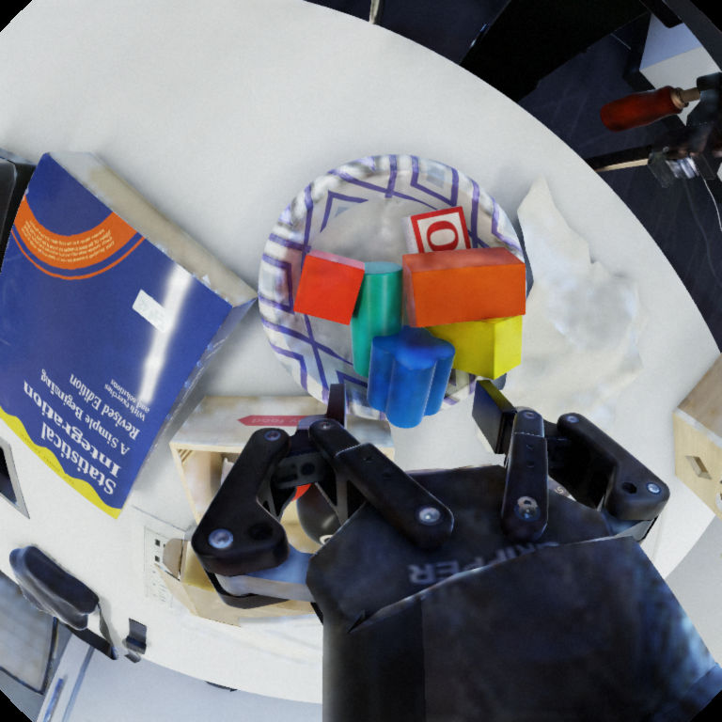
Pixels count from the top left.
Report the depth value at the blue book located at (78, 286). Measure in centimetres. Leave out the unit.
15.0

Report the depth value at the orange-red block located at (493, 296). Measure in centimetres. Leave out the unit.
15.3

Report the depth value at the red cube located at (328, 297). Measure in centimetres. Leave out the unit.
16.1

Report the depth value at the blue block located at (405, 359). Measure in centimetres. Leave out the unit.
15.9

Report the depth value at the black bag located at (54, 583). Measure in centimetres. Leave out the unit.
29.7

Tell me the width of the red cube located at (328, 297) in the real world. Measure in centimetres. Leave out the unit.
2.9

